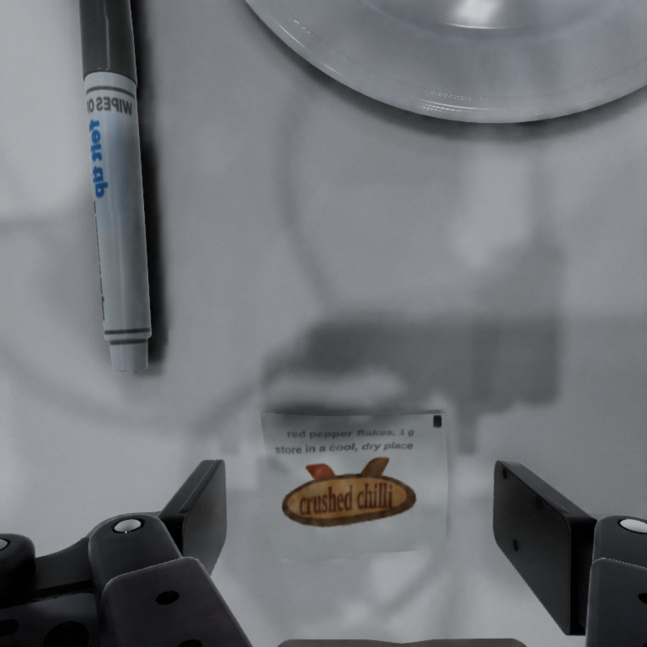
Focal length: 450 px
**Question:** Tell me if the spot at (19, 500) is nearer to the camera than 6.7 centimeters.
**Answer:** no

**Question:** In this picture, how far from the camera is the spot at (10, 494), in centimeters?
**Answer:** 15.0 centimeters

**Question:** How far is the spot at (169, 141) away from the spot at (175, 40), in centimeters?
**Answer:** 3.2 centimeters

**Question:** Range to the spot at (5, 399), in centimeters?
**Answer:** 14.9 centimeters

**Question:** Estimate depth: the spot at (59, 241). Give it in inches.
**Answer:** 5.8 inches

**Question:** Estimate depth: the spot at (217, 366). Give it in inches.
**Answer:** 5.8 inches

